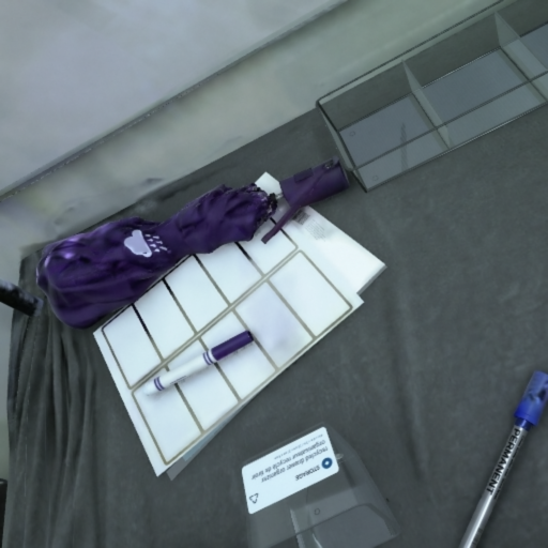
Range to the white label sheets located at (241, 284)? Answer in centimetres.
64.7 cm
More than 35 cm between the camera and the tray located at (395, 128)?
yes
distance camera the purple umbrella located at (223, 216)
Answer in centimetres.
64.9 cm
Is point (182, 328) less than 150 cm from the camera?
yes
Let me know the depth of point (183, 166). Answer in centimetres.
76.7 cm
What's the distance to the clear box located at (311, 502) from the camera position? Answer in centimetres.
40.8 cm
